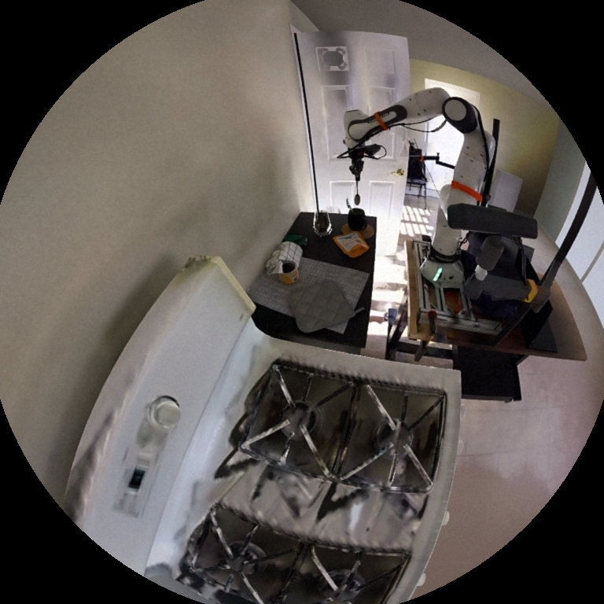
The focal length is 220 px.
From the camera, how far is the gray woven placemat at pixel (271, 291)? 92.0 centimeters
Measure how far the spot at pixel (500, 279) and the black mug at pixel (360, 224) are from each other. 90.9 centimeters
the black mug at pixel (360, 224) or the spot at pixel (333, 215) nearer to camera The black mug at pixel (360, 224)
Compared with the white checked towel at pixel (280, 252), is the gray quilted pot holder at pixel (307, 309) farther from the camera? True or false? False
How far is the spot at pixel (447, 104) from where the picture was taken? 33.7 centimeters
